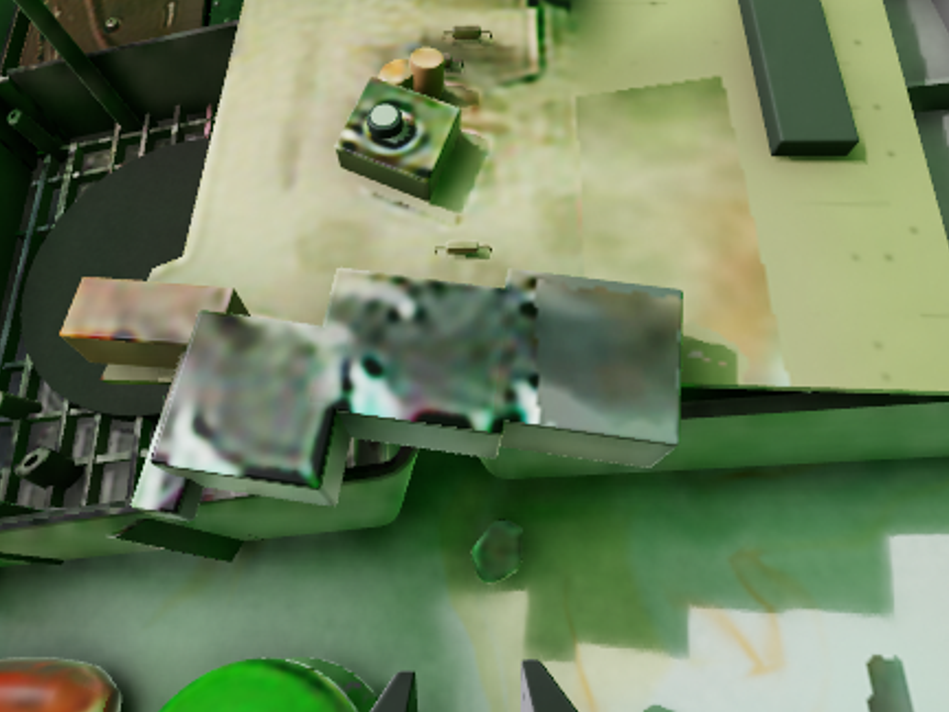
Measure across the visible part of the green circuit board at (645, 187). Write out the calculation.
Physical size ≈ 12.3 cm
Edges: (187, 242), (924, 155)
Size in the image = √((924 - 187)² + (242 - 155)²) = 742 px
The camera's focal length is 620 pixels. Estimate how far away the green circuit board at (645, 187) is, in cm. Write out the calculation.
Depth = focal length × physical size / size in the image = 620 × 12.3 / 742 = 10.3 cm
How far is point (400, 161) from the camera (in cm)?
9.8
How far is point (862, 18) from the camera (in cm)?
11.6
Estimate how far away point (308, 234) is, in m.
0.10
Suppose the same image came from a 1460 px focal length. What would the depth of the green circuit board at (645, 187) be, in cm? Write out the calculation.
Depth = focal length × physical size / size in the image = 1460 × 12.3 / 742 = 24.2 cm
